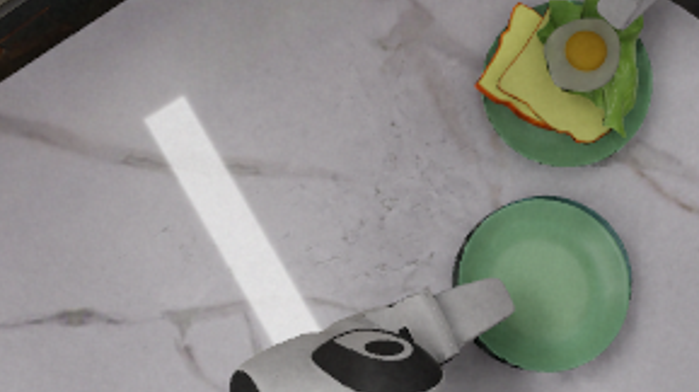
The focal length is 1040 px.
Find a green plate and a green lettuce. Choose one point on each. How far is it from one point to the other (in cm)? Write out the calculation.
Green plate: at (557, 315), depth ≈ 107.1 cm
Green lettuce: at (615, 112), depth ≈ 107.3 cm
Difference across the image ≈ 21.8 cm
Depth difference = 107.3 - 107.1 = 0.2 cm
Straight-line distance = √(difference across the image² + depth difference²) = √(21.8² + 0.2²) = 21.8 cm
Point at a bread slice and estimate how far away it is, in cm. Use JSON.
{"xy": [535, 78], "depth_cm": 108.7}
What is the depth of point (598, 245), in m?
1.080
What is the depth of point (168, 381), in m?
1.139
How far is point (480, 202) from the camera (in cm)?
112.1
